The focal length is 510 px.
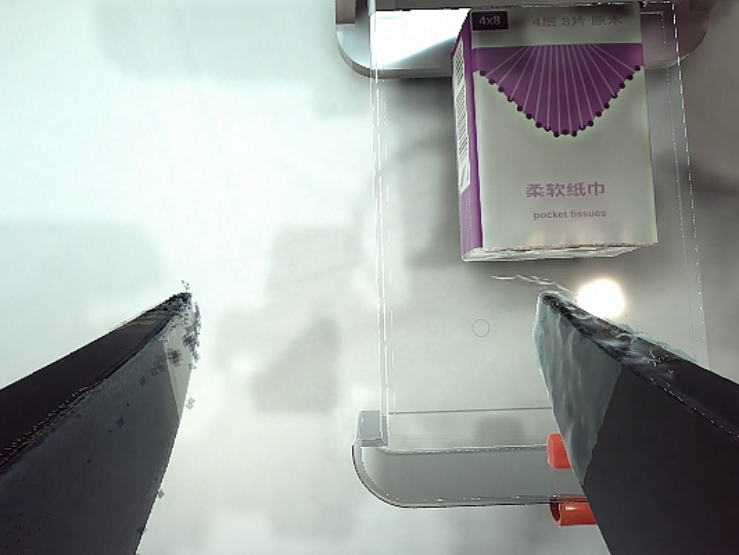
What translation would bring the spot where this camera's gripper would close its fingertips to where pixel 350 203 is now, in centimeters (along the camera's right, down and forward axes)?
(-0.6, -3.5, 8.6)

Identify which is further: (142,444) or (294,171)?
(294,171)

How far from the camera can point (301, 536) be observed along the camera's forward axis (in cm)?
18.0

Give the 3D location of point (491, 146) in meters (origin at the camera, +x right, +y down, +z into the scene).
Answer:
(0.036, -0.039, 0.154)

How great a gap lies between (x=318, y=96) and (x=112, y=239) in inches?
3.64

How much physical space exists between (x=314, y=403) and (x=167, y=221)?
8.5 cm

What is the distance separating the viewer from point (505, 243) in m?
0.152

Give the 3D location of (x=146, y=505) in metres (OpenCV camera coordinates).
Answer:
(-0.035, 0.036, 0.080)

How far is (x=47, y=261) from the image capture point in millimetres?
183

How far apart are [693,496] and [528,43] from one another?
0.135 m

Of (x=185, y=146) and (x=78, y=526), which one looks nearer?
(x=78, y=526)

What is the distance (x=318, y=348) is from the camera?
0.185 m

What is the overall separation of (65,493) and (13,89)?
0.617 feet

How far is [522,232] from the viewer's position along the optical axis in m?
0.152

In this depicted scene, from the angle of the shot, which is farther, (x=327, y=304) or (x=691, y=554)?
(x=327, y=304)

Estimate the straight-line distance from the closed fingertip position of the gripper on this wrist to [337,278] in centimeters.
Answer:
8.5

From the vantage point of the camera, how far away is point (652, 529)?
0.232ft

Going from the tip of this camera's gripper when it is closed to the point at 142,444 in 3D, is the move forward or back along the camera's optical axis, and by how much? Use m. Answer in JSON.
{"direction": "back", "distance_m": 0.027}

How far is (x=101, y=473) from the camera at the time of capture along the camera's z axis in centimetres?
6.6

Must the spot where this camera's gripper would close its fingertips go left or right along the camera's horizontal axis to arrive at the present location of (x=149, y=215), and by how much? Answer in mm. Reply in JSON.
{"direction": "left", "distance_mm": 80}

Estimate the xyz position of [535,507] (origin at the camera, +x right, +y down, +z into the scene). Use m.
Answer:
(0.059, 0.081, 0.185)

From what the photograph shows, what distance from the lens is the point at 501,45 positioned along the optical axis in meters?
0.157

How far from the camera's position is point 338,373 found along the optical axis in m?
0.185

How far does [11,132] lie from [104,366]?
0.545ft

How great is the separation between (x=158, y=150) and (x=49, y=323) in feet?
0.245
